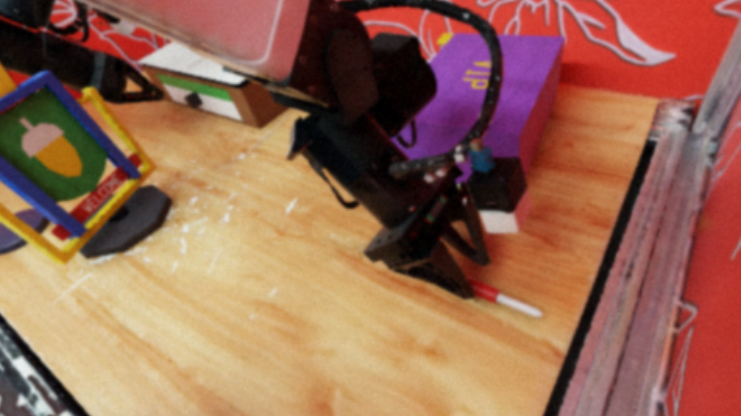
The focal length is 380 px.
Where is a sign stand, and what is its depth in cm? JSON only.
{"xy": [148, 209], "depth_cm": 52.5}
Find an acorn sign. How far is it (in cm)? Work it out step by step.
Position in the image: (75, 170)
Endpoints: (20, 172), (77, 120)
Size in the image = √((77 - 20)² + (172 - 120)²) = 77 px
Physical size ≈ 9.0 cm
Distance = focal length × physical size / size in the image = 380 × 9.0 / 77 = 44.4 cm
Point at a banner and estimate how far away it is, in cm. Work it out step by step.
Position in the image: (83, 211)
Endpoints: (75, 219), (124, 169)
Size in the image = √((124 - 75)² + (219 - 169)²) = 70 px
Physical size ≈ 9.1 cm
Distance = focal length × physical size / size in the image = 380 × 9.1 / 70 = 49.4 cm
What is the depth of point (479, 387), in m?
0.318
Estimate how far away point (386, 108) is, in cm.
31.6
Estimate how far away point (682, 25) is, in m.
0.514
